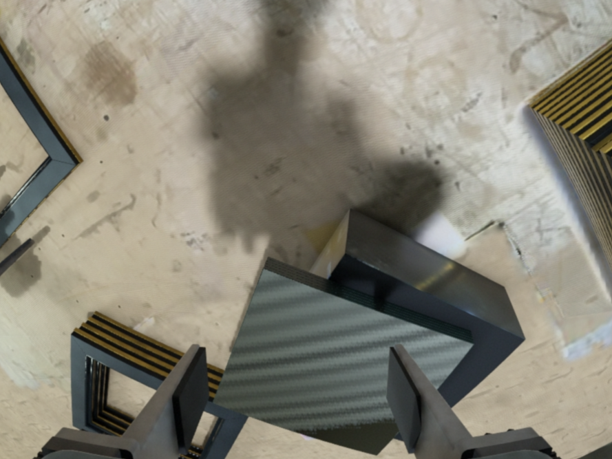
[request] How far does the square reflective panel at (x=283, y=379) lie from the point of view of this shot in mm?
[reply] 327
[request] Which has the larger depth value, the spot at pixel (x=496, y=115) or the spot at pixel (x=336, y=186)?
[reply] spot at pixel (x=336, y=186)
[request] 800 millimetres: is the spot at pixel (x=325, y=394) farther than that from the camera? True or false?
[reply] false
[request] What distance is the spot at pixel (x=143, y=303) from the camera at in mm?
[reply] 431
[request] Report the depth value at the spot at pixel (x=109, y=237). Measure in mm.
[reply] 399
